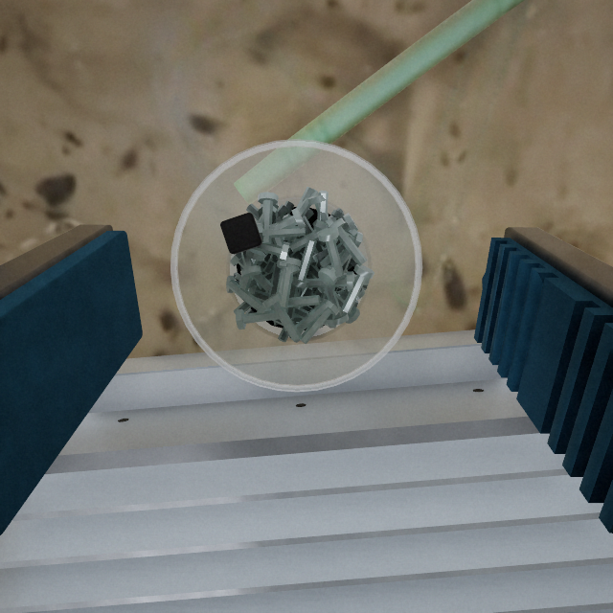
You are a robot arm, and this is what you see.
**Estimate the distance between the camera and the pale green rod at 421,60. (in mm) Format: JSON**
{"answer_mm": 125}

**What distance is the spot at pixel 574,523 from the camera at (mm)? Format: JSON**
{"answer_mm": 103}

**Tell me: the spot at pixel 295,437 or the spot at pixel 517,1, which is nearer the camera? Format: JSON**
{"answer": "spot at pixel 295,437"}

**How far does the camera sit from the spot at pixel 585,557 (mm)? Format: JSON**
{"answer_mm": 92}

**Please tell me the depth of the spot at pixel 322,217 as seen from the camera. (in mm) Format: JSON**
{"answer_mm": 113}

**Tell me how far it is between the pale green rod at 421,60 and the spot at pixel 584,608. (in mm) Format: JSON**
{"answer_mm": 134}

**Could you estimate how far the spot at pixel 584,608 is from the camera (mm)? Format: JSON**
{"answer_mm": 92}

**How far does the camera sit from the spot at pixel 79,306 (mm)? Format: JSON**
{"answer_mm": 65}

